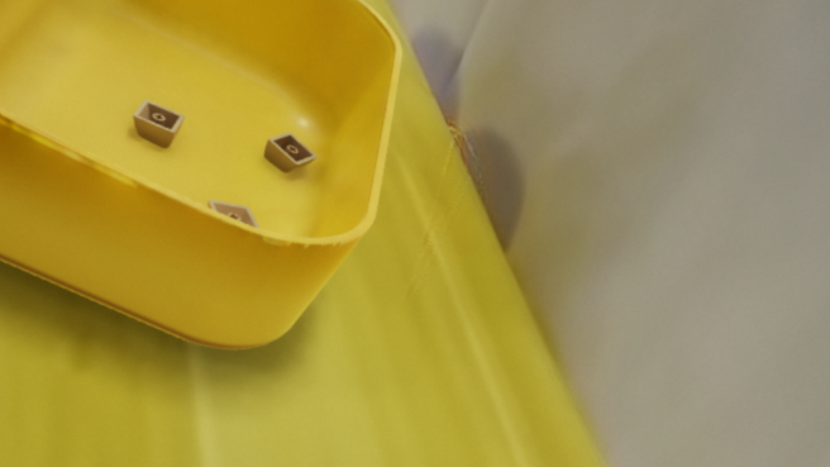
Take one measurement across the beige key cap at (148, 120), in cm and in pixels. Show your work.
Physical span ≈ 2.0 cm
Endpoints: (132, 114), (178, 133)
Apparent span = √((178 − 132)² + (133 − 114)²) = 50 px
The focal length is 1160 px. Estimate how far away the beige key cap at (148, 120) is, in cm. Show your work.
Depth = focal length × physical span ÷ apparent span = 1160 × 2.0 ÷ 50 = 46.4 cm
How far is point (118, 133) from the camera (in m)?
0.473
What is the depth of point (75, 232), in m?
0.365
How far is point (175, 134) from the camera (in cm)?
48.0
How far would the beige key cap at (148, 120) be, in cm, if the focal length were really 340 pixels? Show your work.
Depth = focal length × physical span ÷ apparent span = 340 × 2.0 ÷ 50 = 13.6 cm
